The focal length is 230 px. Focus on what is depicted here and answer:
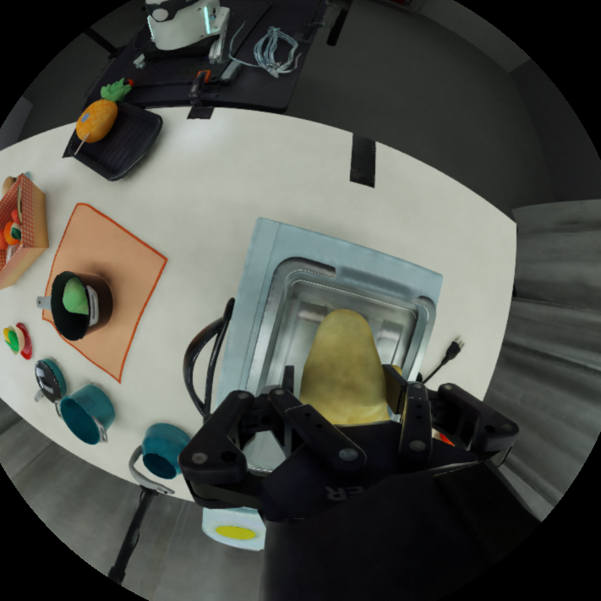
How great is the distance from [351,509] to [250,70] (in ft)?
2.056

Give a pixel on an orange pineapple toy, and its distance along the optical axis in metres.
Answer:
[87,132], 0.218 metres

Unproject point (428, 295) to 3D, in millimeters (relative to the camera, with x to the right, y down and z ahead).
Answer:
(115, -4, 187)

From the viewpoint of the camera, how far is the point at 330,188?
0.367 m

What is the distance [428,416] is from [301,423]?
5.3 cm

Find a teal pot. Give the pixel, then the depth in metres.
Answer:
[86,424], 0.306 metres

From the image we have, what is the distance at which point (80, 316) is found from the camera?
30.7 cm

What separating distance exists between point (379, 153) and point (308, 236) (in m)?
0.349

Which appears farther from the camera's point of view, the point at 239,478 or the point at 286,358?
the point at 286,358

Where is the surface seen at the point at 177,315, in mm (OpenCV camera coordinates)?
(-206, 26, 353)

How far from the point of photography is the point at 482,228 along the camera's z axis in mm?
430

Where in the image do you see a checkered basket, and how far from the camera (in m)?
[37,229], 0.239 m

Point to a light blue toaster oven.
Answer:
(277, 241)

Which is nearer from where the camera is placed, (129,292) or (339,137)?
(129,292)

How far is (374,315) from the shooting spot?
0.636 feet

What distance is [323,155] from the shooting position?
358 mm

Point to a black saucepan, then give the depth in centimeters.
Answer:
(96, 319), 25.4 centimeters

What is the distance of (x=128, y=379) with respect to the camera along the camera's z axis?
349 millimetres

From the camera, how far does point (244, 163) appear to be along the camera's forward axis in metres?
0.340

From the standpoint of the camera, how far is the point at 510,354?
122.8cm

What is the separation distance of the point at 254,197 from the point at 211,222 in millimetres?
81

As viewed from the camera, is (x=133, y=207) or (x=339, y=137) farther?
(x=339, y=137)
